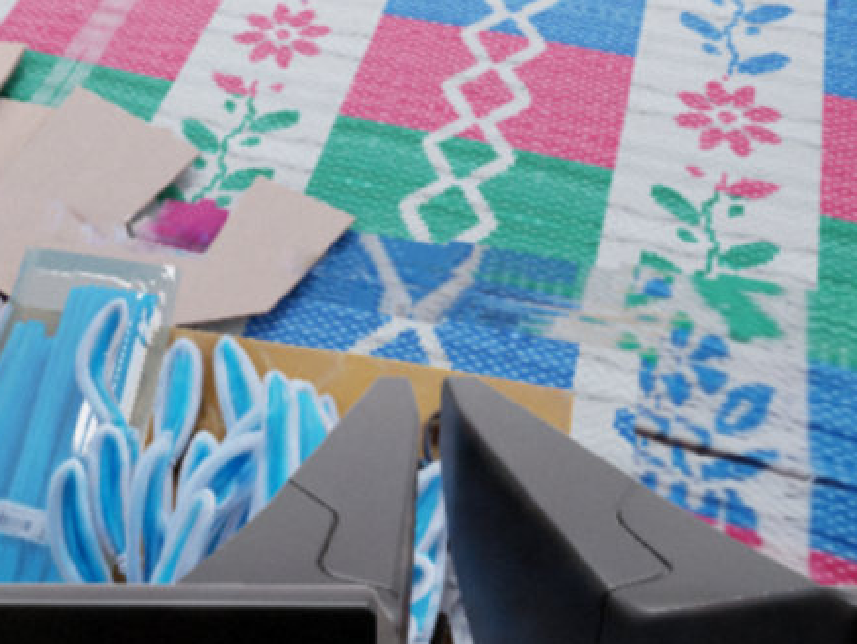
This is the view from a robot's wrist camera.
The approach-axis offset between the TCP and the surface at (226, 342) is 0.366 m.
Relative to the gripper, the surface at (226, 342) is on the left.
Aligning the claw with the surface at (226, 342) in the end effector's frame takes 0.075 m left and 0.159 m down.
